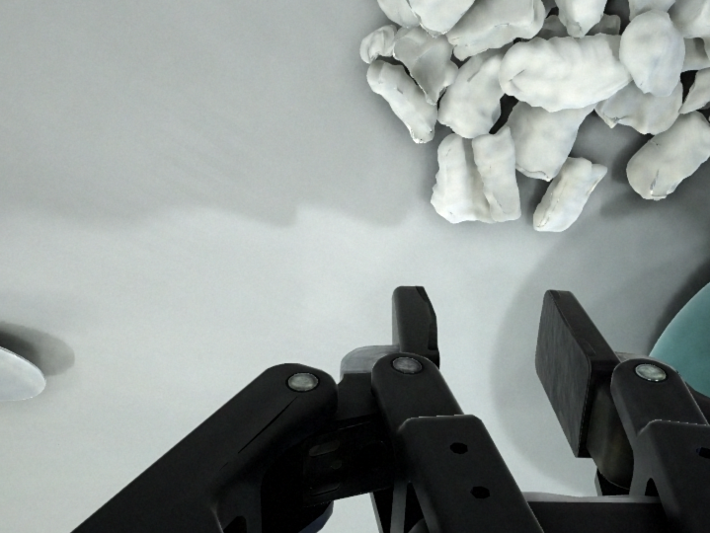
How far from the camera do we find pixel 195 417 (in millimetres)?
282

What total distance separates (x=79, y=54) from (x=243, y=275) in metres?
0.086

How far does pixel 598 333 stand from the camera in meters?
0.146

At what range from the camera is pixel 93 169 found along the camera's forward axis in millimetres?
221

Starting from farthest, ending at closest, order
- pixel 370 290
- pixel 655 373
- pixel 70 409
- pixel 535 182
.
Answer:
1. pixel 70 409
2. pixel 370 290
3. pixel 535 182
4. pixel 655 373

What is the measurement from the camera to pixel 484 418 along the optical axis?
0.285 meters

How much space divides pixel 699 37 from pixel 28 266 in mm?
216

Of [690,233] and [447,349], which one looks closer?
[690,233]

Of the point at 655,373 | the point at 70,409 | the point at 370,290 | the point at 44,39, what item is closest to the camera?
the point at 655,373

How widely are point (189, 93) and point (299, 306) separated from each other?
8.4cm

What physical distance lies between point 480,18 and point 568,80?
0.093 ft

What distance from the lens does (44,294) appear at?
248 mm

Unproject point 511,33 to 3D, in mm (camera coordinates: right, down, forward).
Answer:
(41, -62, 184)

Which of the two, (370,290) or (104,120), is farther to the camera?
(370,290)

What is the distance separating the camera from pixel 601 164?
0.724 ft

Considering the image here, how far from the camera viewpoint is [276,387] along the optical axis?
118 mm

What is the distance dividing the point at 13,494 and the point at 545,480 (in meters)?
0.223

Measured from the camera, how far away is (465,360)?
10.53 inches

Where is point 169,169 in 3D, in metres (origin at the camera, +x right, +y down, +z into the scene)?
(-0.057, -0.030, 0.221)

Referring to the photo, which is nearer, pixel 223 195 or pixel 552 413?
pixel 223 195

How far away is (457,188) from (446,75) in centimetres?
3.4

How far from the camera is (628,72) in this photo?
180mm

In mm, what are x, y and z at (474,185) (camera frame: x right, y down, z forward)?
(36, -24, 212)
